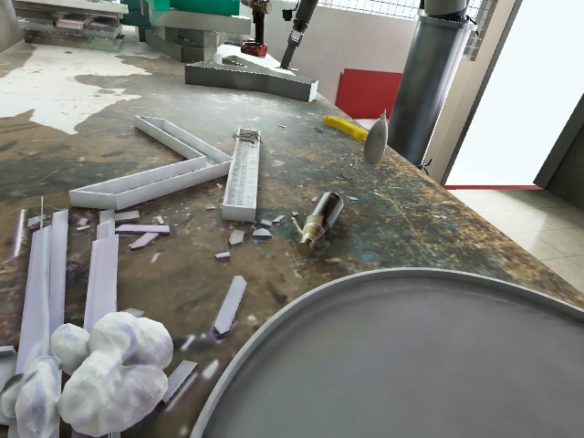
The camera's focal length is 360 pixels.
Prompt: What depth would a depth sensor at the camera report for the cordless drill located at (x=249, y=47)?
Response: 154.6 centimeters.

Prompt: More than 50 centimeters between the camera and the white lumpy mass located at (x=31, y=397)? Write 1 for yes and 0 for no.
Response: 0

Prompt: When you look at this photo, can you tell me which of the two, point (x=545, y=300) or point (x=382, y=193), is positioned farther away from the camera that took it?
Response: Point (x=382, y=193).

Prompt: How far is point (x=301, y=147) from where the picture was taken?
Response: 73.5 centimeters.

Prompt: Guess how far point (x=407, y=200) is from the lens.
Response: 60.2 centimeters.

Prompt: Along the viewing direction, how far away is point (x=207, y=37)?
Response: 124.4 centimeters.

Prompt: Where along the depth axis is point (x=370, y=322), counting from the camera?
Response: 35.4 centimeters.

